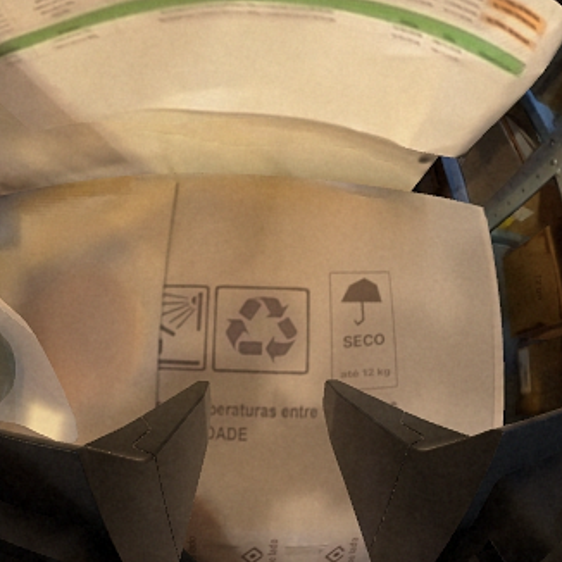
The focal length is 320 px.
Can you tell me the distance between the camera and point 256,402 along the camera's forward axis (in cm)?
18.8

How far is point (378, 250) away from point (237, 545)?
0.732 ft

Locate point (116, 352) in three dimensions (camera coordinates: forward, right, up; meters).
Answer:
(0.185, -0.105, -0.045)

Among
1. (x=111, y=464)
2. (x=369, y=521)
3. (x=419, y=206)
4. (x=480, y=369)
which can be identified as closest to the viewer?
(x=111, y=464)

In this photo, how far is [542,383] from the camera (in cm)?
55.2

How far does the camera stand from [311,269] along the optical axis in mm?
212

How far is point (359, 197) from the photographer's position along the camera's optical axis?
0.232 metres

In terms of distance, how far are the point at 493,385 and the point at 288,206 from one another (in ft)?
0.676

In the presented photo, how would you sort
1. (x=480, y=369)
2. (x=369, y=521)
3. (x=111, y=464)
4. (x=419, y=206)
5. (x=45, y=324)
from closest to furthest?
(x=111, y=464), (x=369, y=521), (x=45, y=324), (x=480, y=369), (x=419, y=206)

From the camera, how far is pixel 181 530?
5.9 centimetres

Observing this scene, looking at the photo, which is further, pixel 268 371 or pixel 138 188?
pixel 138 188

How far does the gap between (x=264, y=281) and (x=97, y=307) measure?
4.49 inches

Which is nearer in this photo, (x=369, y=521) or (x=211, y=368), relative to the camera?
(x=369, y=521)

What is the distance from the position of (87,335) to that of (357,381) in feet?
0.593

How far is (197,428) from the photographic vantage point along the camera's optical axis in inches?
3.03

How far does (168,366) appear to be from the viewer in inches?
7.39

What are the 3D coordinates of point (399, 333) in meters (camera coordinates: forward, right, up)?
(0.206, 0.080, -0.034)

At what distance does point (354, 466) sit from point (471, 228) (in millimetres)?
231

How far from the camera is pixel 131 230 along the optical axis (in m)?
0.208

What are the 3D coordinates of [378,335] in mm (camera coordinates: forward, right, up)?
(205, 64, -35)

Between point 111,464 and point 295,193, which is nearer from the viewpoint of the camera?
point 111,464

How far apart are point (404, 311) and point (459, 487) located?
181mm

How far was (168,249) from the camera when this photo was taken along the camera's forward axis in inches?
8.13
